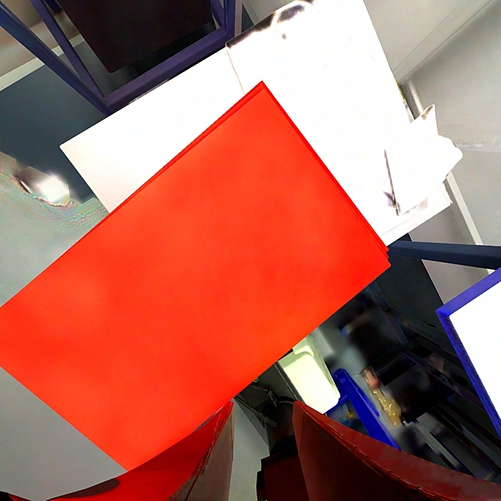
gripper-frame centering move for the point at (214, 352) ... 4.5 cm left, 6.3 cm down
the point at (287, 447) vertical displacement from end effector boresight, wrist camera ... 23.2 cm down
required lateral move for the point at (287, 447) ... right
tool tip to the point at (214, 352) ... 12.8 cm
